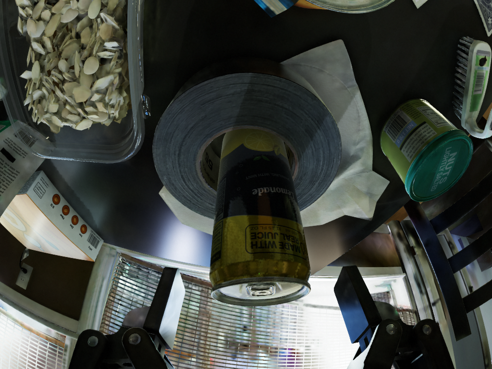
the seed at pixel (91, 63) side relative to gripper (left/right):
left
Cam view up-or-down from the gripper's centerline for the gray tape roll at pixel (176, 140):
up
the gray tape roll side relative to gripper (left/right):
left
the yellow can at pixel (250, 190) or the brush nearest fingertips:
the yellow can
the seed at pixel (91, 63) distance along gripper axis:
3 cm
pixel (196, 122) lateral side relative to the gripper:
left
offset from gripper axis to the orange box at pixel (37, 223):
37 cm left, then 8 cm down
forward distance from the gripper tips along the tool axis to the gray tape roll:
6 cm
